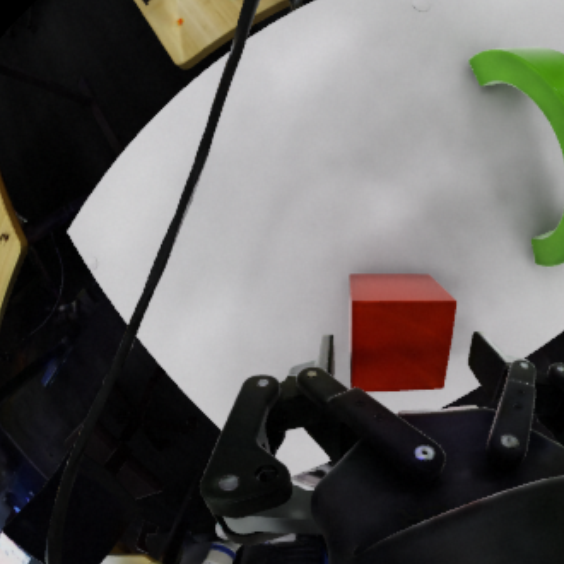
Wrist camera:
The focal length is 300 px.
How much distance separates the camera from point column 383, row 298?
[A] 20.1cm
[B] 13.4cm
B
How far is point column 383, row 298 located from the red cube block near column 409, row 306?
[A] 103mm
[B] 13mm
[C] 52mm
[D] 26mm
B
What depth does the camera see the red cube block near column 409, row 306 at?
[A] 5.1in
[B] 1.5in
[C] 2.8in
A
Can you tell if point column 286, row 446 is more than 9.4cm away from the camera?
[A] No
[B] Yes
B
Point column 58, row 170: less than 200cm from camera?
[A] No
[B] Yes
B
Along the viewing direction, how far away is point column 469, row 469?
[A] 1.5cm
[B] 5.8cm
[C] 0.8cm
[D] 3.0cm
B
